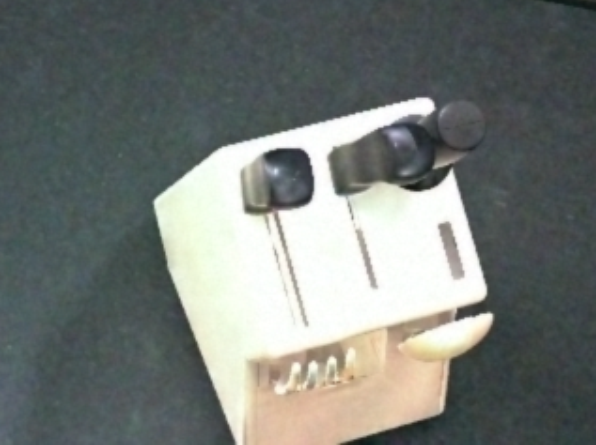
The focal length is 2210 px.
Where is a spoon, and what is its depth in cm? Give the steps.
Position in the image: (463, 337)
Edges: (398, 347), (486, 333)
Span in pixels = √((486 - 398)² + (347 - 333)²) = 89 px
Real span ≈ 2.7 cm
Depth = focal length × real span / span in pixels = 2210 × 2.7 / 89 = 67.0 cm
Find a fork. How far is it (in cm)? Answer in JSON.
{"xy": [305, 374], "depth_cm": 68.9}
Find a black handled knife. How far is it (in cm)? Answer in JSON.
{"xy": [262, 177], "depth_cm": 62.3}
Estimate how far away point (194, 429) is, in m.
0.76
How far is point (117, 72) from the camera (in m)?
0.86
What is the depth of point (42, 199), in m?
0.82
